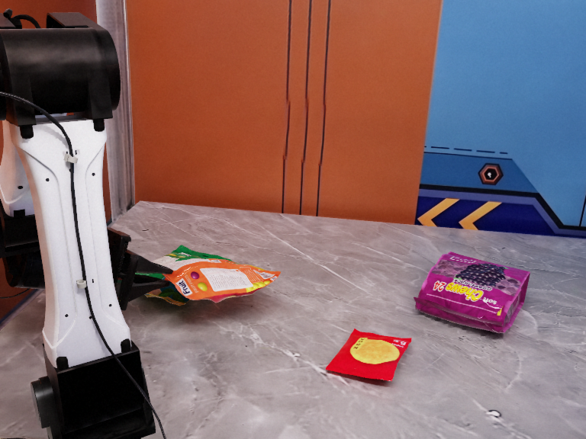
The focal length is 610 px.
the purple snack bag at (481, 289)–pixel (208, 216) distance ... 58.4 centimeters
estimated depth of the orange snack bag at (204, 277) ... 80.8 centimeters
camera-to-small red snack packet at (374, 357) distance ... 76.0 centimeters
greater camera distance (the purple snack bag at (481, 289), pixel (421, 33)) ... Pixel (421, 33)
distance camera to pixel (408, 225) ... 124.4 centimeters
